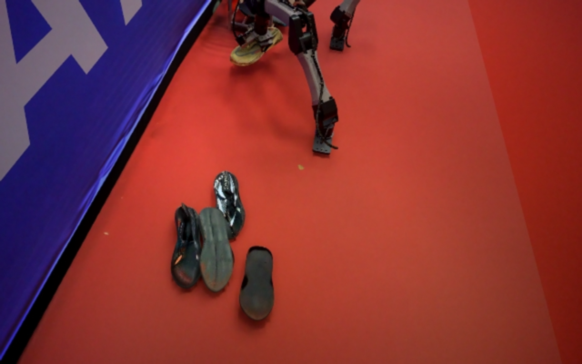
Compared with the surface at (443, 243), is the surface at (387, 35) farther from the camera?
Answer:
Yes
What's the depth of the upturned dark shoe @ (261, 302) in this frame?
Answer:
1.13 metres
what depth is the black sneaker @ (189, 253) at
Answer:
1.19 metres
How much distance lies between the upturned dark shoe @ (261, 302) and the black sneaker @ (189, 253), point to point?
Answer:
0.26 metres
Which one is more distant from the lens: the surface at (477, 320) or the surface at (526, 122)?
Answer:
The surface at (526, 122)
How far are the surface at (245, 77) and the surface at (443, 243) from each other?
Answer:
1.07 metres
